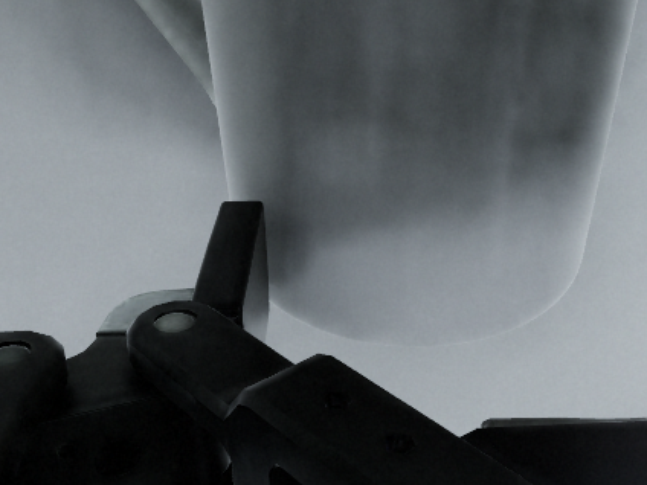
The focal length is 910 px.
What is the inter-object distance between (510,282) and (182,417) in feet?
0.214

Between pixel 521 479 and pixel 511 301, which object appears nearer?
pixel 521 479

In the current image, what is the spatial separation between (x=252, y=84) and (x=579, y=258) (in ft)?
0.228

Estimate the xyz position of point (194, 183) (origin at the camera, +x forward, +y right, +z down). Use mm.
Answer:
(218, -30, -14)

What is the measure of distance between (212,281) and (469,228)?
4.3 centimetres

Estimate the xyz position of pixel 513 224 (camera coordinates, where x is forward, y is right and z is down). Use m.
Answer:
(0.146, 0.031, -0.003)

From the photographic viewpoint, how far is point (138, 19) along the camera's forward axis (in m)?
0.200

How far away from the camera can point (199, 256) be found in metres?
0.227

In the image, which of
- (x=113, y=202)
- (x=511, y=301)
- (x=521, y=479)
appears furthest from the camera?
(x=113, y=202)

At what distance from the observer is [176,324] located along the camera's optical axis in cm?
11.2

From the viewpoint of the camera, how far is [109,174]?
21.7cm

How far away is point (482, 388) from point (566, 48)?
133mm

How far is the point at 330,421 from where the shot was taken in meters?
0.087

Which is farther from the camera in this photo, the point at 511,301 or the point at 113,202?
the point at 113,202

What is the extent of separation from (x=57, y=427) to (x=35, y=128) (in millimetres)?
120

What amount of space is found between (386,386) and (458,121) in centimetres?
12.6

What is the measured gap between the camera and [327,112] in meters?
0.136

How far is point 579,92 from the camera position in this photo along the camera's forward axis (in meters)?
0.138

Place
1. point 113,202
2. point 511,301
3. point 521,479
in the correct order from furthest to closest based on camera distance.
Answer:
point 113,202
point 511,301
point 521,479

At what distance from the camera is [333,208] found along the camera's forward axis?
14.5 centimetres

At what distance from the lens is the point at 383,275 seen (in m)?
0.150

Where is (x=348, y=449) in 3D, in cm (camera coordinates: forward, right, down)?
(8.4, 0.2, 1.8)
